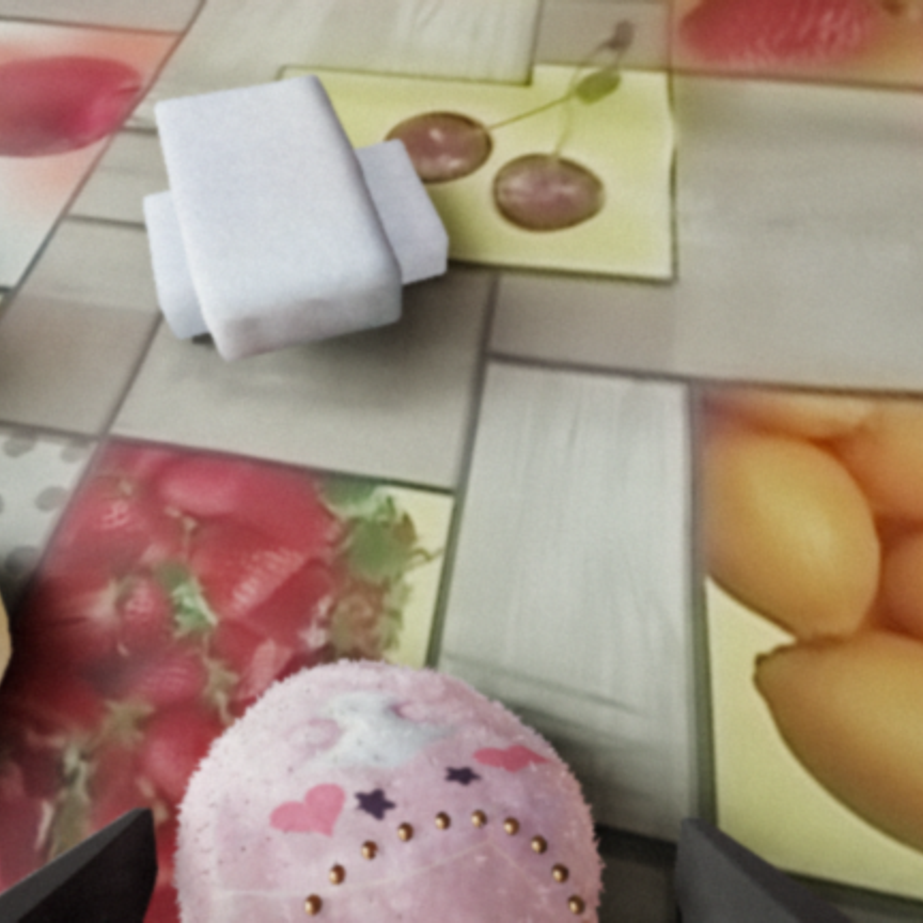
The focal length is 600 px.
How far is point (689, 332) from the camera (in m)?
0.179
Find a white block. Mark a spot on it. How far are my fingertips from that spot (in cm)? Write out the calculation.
Where the fingertips would meet: pixel (410, 845), depth ≈ 9.9 cm
White block: pixel (302, 227), depth ≈ 15.7 cm
Forward = object depth - fingertip depth = 15.7 - 9.9 = 5.8 cm
Right of the fingertips ≈ -2.7 cm
Down from the fingertips ≈ -12.5 cm
Distance = sqrt(forward^2 + right^2 + down^2) = sqrt(5.8^2 + (-2.7)^2 + (-12.5)^2) = 14.0 cm
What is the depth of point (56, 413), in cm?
18.1
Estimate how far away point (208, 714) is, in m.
0.139
